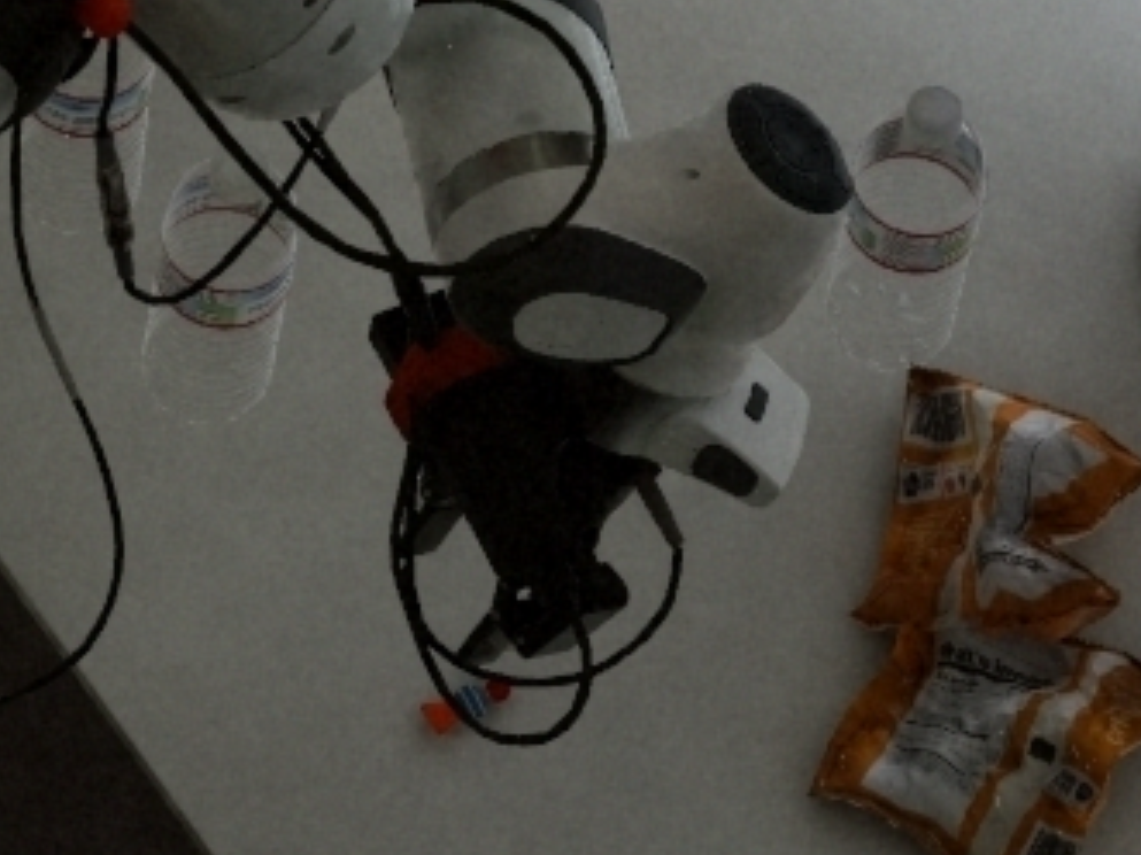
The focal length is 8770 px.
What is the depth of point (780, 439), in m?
3.909
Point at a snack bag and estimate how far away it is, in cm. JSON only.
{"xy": [987, 784], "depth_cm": 406.6}
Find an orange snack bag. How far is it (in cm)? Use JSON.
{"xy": [987, 522], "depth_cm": 410.4}
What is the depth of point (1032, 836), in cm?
406.0
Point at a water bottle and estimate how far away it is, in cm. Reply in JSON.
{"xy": [918, 239], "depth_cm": 409.6}
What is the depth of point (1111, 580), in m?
4.162
